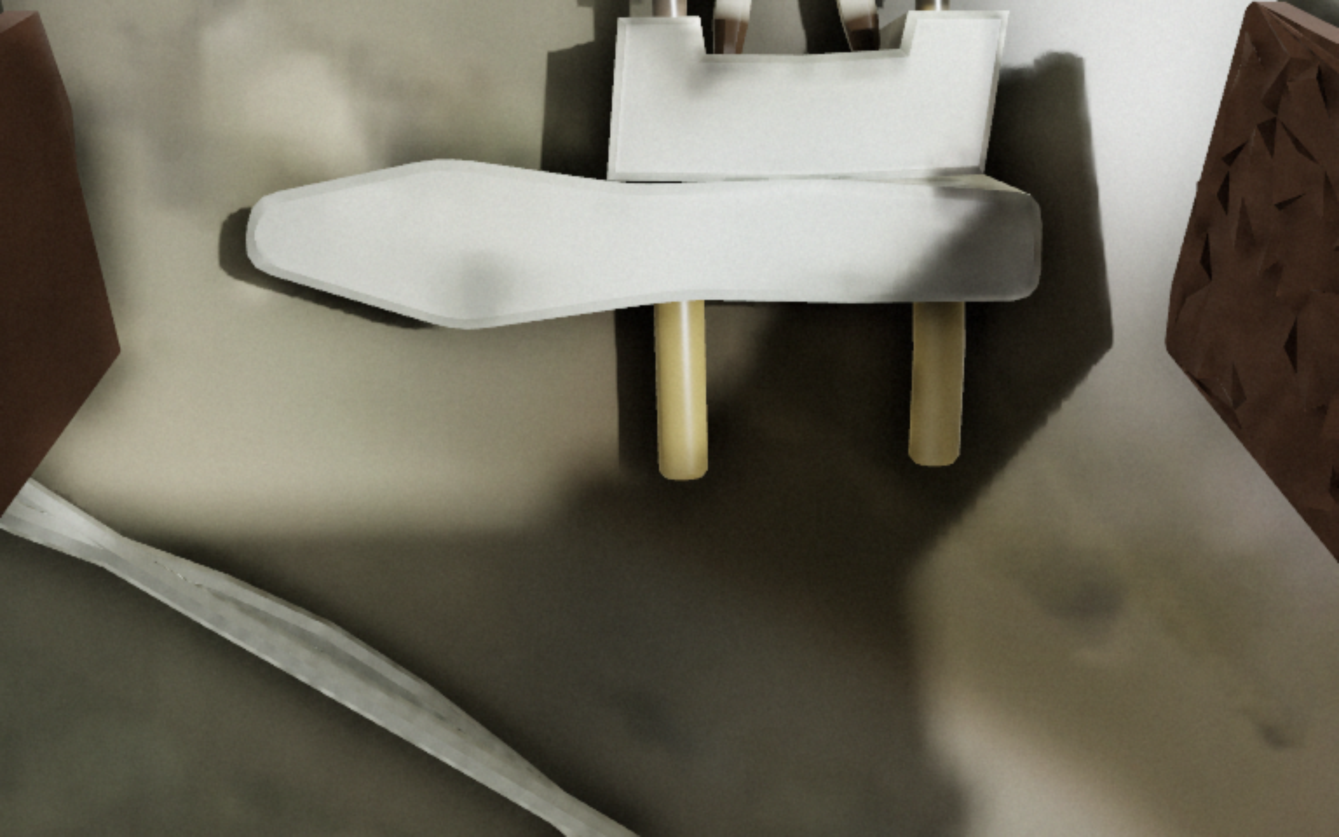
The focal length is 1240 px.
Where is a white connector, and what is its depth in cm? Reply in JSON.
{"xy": [447, 238], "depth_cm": 8.9}
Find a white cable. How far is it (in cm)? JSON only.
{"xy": [394, 698], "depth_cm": 10.5}
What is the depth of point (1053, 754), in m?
0.113
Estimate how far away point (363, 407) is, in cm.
10.4
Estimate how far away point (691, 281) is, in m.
0.090
